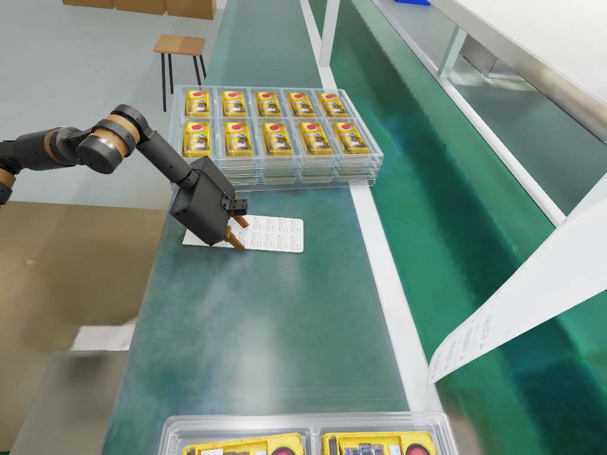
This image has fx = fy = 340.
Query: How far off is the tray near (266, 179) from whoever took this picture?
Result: 0.794 metres.
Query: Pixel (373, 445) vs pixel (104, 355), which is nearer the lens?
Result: Pixel (373, 445).
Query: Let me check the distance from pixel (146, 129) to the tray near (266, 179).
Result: 0.321 metres.
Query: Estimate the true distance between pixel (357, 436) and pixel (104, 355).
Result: 0.554 metres.
